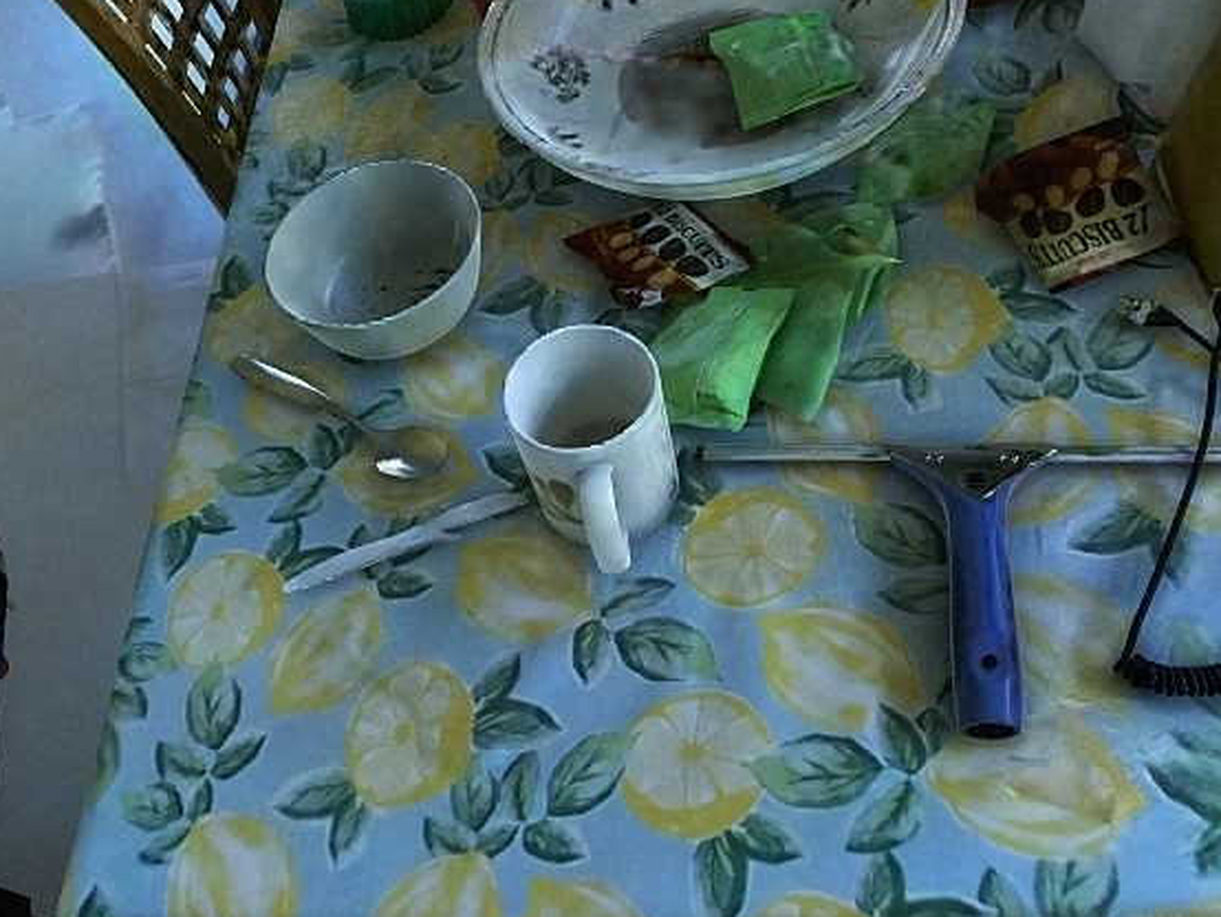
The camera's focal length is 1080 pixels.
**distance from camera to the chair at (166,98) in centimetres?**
112.6

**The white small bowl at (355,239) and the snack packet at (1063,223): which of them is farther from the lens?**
white small bowl

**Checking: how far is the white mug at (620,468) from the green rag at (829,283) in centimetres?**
18.6

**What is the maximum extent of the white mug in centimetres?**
12.7

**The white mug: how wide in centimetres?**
8.2

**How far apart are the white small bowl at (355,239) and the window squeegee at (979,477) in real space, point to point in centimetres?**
44.7

